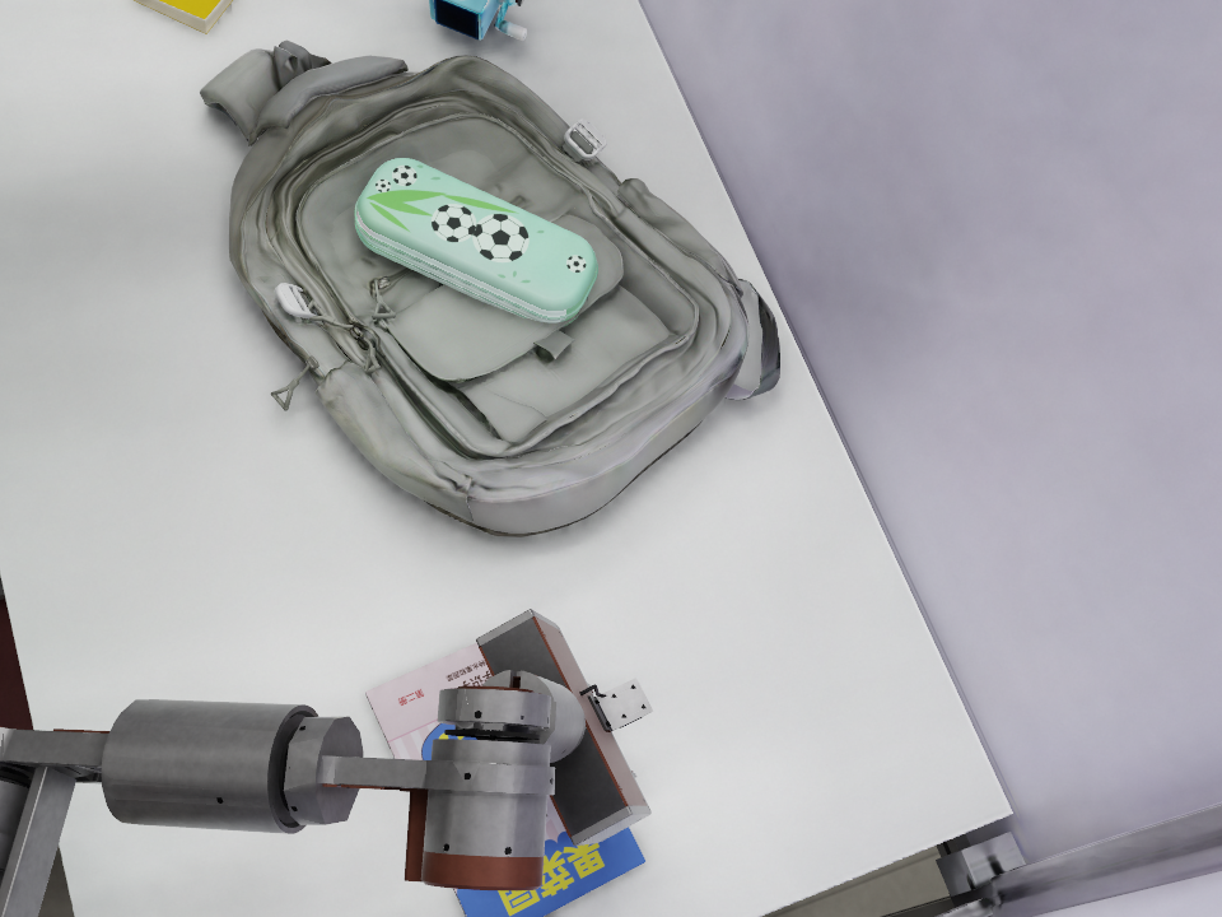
How about the green pencil case, does it exceed 0.04 metres across?
(A) Yes
(B) No

A

Guess how far the grey backpack is from the lens.
(A) 1.799 metres
(B) 1.097 metres

B

How much length does the green pencil case have?
(A) 0.209 metres
(B) 0.096 metres

A

how far apart the grey backpack at pixel (477, 420) and the green pencil case at pixel (560, 264)
(A) 0.338 metres
(B) 0.154 metres
(C) 0.070 metres
(D) 0.032 metres

B

